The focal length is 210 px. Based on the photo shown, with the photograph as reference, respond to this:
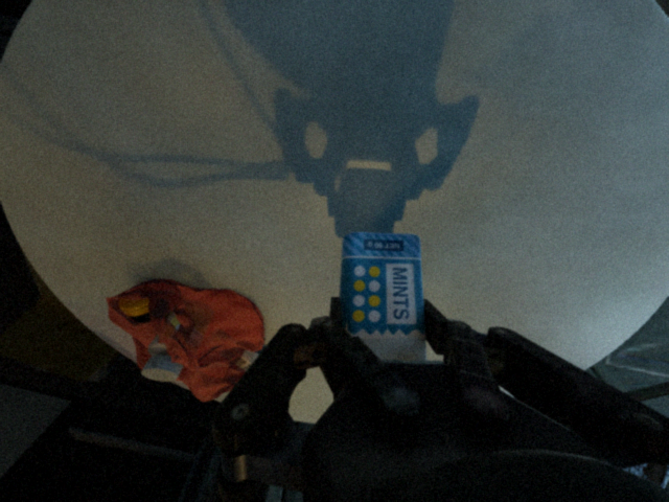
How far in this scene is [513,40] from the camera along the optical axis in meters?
0.140

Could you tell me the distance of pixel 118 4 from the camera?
0.143 m

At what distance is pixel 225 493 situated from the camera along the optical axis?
0.207ft

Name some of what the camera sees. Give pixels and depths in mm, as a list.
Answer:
- orange plastic bag (208, 359): 300 mm

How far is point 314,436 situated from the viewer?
2.40 inches

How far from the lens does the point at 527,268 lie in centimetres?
24.9

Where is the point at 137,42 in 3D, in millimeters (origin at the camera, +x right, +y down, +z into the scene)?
(-143, -152, 154)

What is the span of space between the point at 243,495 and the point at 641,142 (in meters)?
0.332

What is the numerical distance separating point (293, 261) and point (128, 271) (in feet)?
0.795

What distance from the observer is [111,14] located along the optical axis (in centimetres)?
14.6

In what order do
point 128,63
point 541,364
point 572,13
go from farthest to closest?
point 128,63 > point 572,13 > point 541,364

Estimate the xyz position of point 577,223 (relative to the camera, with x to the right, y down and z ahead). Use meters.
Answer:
(0.243, -0.028, 0.212)

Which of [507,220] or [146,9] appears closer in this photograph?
[146,9]

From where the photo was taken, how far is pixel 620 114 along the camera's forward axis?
0.159m

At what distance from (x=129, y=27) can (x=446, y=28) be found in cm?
22.0

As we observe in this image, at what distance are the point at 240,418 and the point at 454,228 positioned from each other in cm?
23.6

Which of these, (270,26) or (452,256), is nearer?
(270,26)

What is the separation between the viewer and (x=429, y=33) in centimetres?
14.1
